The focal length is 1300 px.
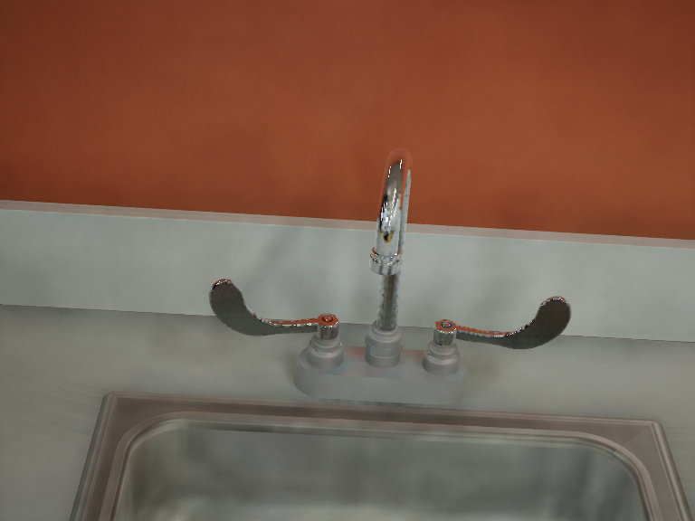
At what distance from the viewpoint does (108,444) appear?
104.5cm

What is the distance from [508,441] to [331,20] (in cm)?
38.5

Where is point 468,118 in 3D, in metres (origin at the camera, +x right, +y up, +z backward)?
(0.106, 0.125, -1.133)

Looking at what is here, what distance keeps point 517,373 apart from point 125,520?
0.37 m

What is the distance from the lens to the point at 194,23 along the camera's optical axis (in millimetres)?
1089

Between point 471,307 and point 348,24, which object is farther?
point 471,307

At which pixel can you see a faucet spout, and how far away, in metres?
[390,261], 0.976 metres

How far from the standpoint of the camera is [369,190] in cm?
117.1

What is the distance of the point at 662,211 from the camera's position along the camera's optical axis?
1180mm

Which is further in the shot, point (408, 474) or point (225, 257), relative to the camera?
point (225, 257)

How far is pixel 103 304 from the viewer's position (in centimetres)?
121.5

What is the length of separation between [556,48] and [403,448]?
14.29 inches

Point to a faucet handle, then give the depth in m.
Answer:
(236,314), 1.087 m

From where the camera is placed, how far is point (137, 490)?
107.9cm

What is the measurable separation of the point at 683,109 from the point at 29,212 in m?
0.59

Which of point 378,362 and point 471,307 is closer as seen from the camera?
point 378,362

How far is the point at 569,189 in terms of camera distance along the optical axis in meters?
1.17

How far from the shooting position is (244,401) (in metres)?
1.10

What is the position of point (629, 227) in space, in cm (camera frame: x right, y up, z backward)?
(25.9, 3.0, -118.9)
